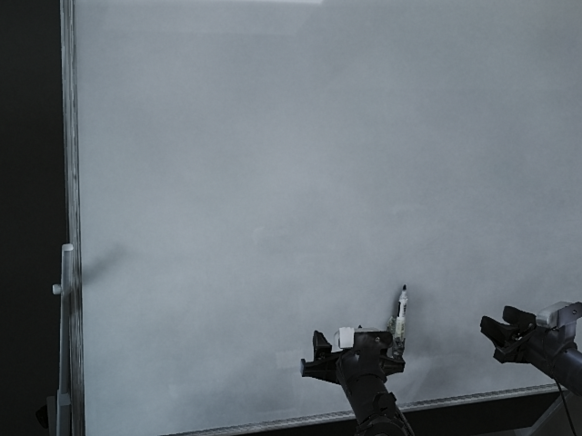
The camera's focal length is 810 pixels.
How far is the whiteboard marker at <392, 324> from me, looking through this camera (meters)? around 1.41 m
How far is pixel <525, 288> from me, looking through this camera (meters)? around 1.50 m
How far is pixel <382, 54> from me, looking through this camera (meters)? around 1.26 m
